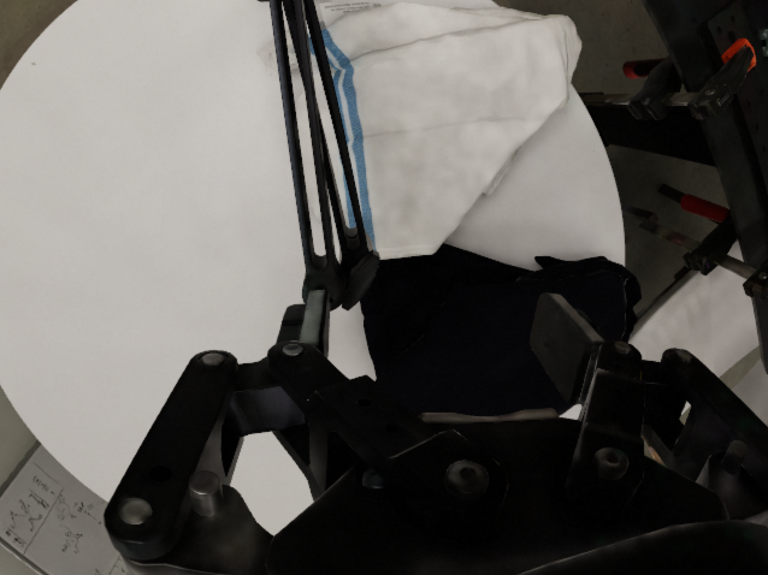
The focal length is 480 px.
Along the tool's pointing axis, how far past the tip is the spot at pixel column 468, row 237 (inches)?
about 13.6 in
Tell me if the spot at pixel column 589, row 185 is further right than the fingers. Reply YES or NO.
YES
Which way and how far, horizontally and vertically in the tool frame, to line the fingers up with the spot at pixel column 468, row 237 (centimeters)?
10.8 cm right, 7.9 cm down
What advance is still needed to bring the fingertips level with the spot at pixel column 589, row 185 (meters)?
about 0.349 m
